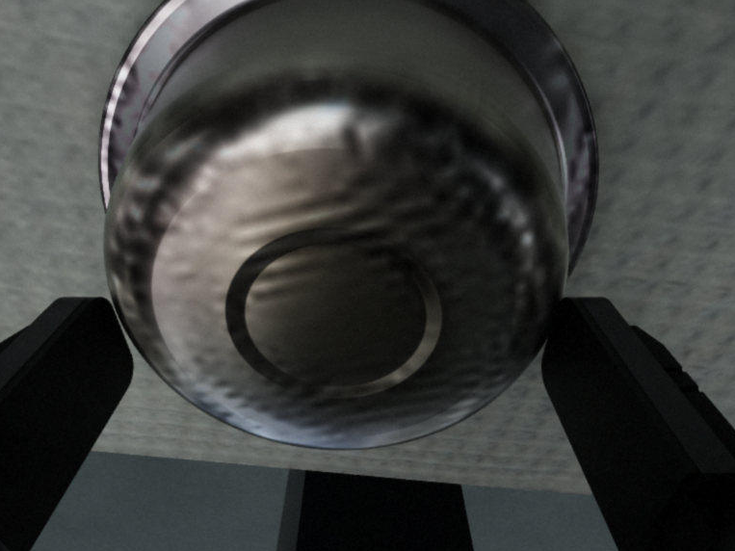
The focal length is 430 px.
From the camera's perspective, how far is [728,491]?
5.2cm

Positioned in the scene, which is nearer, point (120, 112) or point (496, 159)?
point (496, 159)

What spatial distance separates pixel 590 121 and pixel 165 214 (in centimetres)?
9.4

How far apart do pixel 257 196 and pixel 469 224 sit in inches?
1.30

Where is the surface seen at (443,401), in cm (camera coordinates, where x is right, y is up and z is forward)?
(1.6, -2.6, 9.0)

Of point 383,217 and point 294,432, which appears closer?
point 383,217

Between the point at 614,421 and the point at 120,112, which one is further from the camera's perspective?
the point at 120,112

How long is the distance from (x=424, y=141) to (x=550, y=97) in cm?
5.3

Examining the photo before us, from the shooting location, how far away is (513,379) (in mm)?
90

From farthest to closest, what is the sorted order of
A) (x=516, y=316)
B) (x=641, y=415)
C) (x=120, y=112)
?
(x=120, y=112)
(x=516, y=316)
(x=641, y=415)

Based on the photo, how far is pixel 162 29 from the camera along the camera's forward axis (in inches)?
3.58

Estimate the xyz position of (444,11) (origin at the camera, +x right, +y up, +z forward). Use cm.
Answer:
(1.6, 5.4, 8.8)

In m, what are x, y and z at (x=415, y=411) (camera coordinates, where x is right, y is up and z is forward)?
(0.010, -0.029, 0.092)

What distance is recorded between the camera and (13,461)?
0.196ft

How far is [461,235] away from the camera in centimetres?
7.0

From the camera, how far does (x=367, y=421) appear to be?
9.4 centimetres

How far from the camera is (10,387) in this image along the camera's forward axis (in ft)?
0.20

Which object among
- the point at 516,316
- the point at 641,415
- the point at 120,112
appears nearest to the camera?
the point at 641,415

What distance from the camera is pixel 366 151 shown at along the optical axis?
6.2 cm

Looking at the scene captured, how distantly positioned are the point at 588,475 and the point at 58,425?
0.09 meters

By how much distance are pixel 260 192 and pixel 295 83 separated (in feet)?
0.05

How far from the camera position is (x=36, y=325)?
0.07 metres
